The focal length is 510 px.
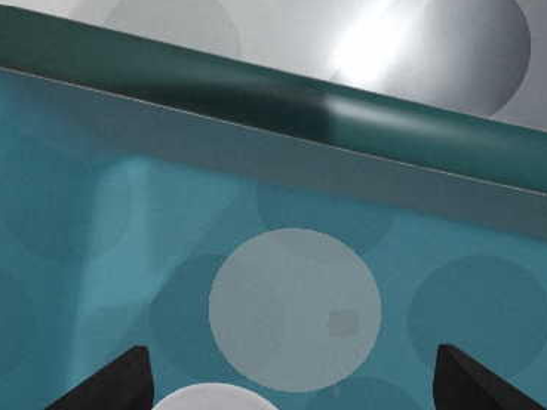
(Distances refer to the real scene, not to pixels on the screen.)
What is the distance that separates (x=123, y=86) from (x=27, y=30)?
0.062ft

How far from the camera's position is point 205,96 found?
0.298 feet

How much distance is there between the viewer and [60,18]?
0.297 ft

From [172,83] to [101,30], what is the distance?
0.015 meters

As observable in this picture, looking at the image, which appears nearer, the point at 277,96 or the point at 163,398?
the point at 277,96

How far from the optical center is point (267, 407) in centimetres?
18.7

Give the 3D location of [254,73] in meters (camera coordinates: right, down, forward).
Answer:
(-0.003, -0.023, 0.090)

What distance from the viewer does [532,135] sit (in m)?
0.090

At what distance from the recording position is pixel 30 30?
0.090 meters

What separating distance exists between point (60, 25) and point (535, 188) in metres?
0.090

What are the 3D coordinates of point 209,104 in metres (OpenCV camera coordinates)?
(-0.011, -0.018, 0.091)

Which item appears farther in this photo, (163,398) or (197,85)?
(163,398)

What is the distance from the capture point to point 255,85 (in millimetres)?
90

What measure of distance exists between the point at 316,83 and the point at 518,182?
41mm

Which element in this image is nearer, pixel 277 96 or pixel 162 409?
pixel 277 96

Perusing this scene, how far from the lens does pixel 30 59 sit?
9.1 cm

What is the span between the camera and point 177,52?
90 mm

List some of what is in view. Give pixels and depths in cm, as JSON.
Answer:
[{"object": "translucent disc", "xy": [263, 323], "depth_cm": 18.3}]
